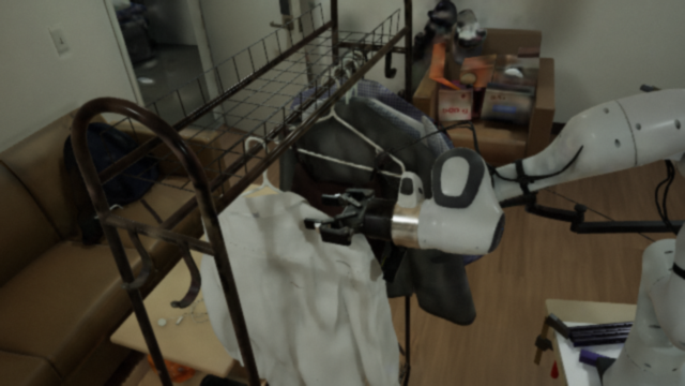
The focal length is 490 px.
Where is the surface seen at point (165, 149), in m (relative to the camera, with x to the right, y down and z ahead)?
(-0.961, -0.235, 2.651)

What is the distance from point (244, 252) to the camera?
41.31 inches

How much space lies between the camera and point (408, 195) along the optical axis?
0.85 meters

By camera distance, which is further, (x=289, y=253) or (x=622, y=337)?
(x=622, y=337)

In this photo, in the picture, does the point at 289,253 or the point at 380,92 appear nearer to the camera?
the point at 289,253

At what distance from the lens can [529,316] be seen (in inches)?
92.25

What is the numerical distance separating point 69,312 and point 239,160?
4.871 feet

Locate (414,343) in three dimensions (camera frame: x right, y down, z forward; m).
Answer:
(0.334, 0.695, 2.257)

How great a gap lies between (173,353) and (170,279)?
39.0cm

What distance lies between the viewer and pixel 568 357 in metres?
1.29

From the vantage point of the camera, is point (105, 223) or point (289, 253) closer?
point (105, 223)

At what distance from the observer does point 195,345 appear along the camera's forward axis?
1.76 m

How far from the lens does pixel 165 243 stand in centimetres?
230.2

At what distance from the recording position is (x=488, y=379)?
2087 millimetres

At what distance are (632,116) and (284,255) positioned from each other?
664mm

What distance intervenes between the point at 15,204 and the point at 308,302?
5.837 feet

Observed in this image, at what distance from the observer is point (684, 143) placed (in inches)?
28.40
